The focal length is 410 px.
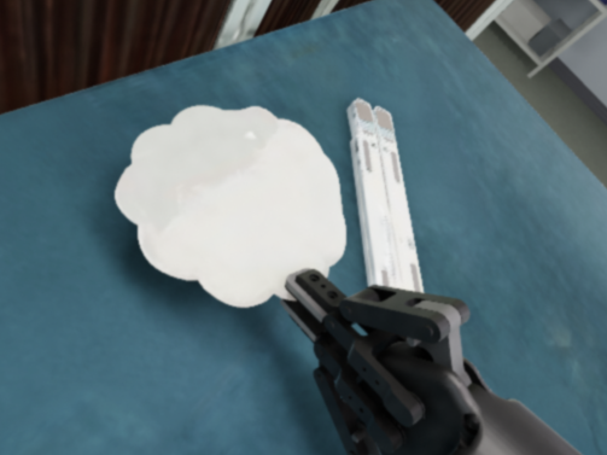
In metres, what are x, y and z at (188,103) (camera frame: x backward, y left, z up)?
(-0.399, 0.112, 0.121)

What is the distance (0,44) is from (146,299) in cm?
26.0

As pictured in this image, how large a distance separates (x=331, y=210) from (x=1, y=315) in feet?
0.748

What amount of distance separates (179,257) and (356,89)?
1.303ft

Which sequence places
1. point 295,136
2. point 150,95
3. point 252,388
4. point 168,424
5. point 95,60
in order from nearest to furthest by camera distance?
point 168,424, point 252,388, point 295,136, point 150,95, point 95,60

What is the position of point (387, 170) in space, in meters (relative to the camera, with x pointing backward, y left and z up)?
(-0.478, -0.095, 0.064)

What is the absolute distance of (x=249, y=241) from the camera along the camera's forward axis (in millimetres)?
272

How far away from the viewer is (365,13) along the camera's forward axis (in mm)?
662

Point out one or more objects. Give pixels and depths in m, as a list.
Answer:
- long white bar (381, 159): 0.482 m
- white cloud shaped plate (235, 240): 0.267 m

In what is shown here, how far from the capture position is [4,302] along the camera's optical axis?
0.250 m

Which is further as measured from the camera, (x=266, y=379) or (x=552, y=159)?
(x=552, y=159)

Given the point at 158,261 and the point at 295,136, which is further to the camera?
the point at 295,136

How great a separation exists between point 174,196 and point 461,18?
4.003 feet

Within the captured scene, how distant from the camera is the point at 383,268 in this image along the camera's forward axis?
1.323 ft

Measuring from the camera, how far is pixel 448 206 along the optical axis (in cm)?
52.9

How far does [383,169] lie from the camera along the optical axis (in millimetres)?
475

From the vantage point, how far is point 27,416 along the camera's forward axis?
230mm

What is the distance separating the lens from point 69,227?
290mm
